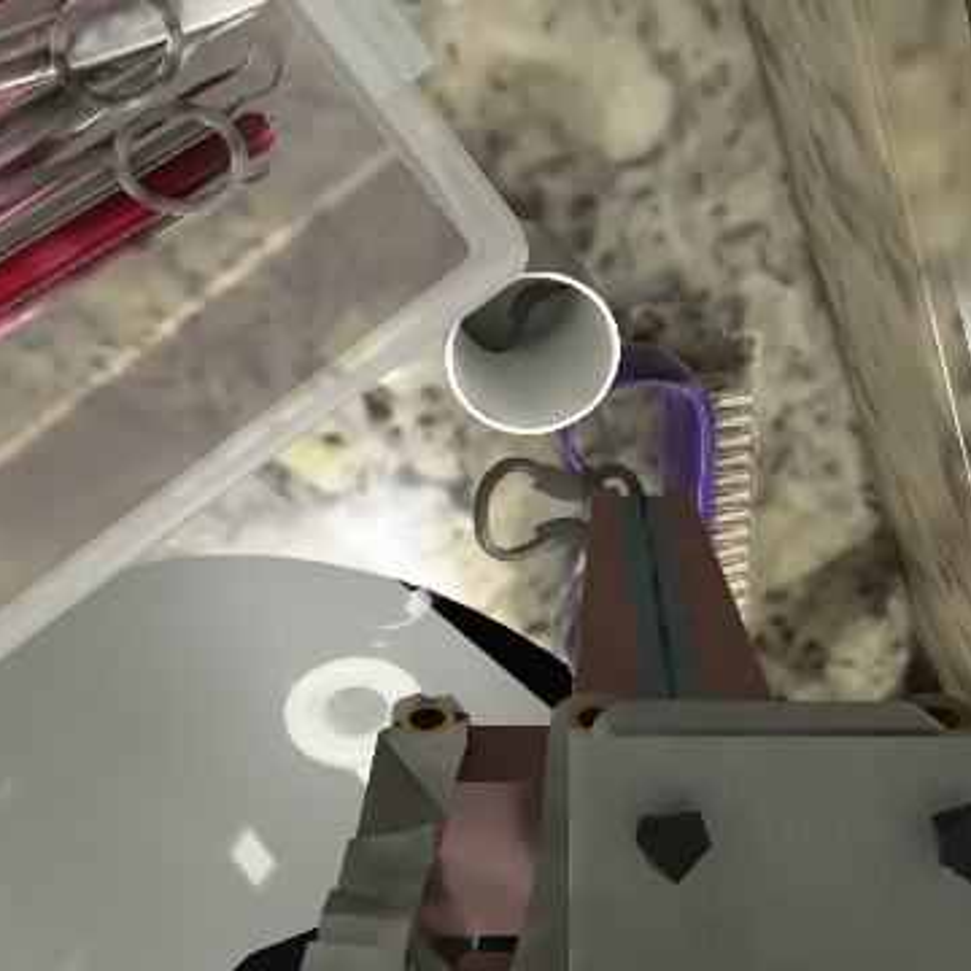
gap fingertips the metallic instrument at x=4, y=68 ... 164 millimetres
